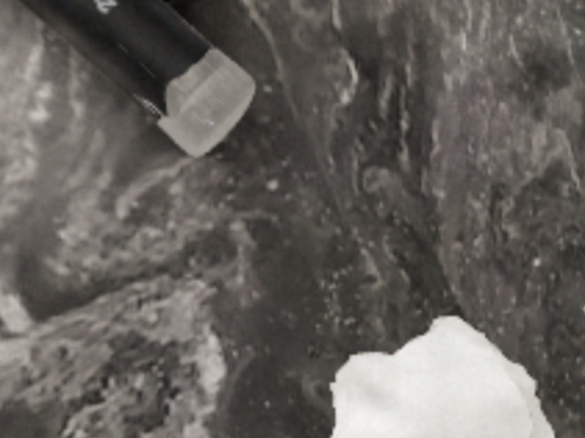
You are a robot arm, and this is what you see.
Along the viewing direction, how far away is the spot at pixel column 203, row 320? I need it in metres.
The spot at pixel column 203, row 320 is at a depth of 0.214 metres.
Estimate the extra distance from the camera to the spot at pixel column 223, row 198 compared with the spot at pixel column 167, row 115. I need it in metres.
The additional distance from the camera to the spot at pixel column 223, row 198, beyond the spot at pixel column 167, row 115, is 0.033 metres.
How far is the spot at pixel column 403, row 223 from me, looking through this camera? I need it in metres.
The photo places the spot at pixel column 403, row 223 at a depth of 0.224 metres.
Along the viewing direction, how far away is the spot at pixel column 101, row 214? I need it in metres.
The distance between the camera and the spot at pixel column 101, row 214 comes out to 0.207 metres.
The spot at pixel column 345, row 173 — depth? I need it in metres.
Relative to the camera, the spot at pixel column 345, row 173 sits at a depth of 0.219 metres.
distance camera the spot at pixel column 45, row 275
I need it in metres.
The spot at pixel column 45, row 275 is at a depth of 0.206 metres.
